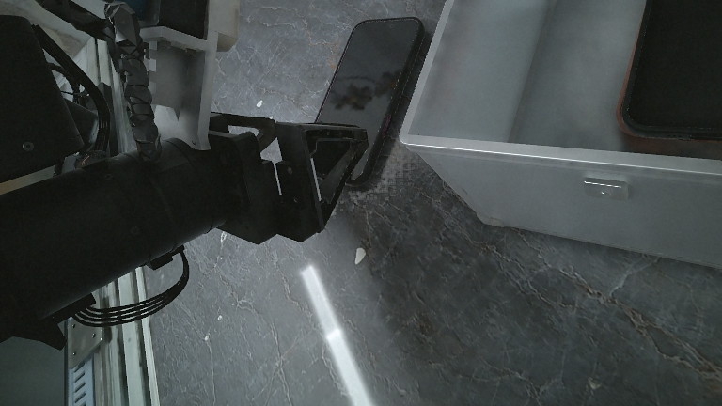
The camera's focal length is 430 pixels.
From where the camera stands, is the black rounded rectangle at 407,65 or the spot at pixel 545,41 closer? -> the spot at pixel 545,41
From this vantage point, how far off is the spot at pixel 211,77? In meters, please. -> about 0.234 meters
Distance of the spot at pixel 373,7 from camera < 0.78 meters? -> yes
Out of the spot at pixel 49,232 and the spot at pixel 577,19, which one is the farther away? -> the spot at pixel 577,19
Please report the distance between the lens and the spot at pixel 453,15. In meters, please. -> about 0.196 meters
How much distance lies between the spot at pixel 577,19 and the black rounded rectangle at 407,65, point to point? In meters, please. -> about 0.122 meters
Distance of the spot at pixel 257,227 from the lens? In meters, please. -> about 0.242 meters
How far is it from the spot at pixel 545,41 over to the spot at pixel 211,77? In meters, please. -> about 0.217 meters
